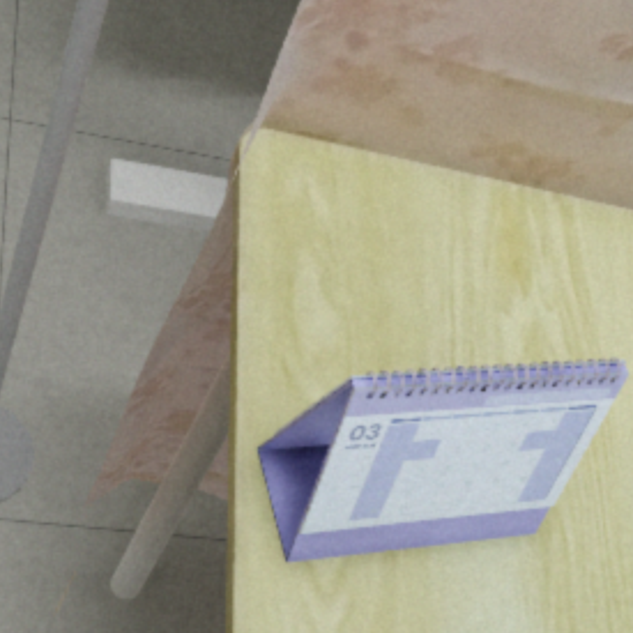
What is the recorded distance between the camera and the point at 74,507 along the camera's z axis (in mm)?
1723

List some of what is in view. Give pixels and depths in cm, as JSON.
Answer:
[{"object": "purple desk calendar", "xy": [484, 450], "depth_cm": 91.0}]

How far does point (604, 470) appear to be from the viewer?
1062mm

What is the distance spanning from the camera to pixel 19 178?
77.25 inches

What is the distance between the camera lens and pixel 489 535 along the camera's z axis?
0.990 meters

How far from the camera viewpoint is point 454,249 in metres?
1.132

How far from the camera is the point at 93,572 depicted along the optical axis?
168.5 cm

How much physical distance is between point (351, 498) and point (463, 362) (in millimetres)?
211

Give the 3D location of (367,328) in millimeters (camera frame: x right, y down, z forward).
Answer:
(38, 9, 1062)

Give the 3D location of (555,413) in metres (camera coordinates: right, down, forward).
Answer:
(0.152, 0.061, 0.906)

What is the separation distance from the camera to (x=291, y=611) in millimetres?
916

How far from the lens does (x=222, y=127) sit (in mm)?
2129
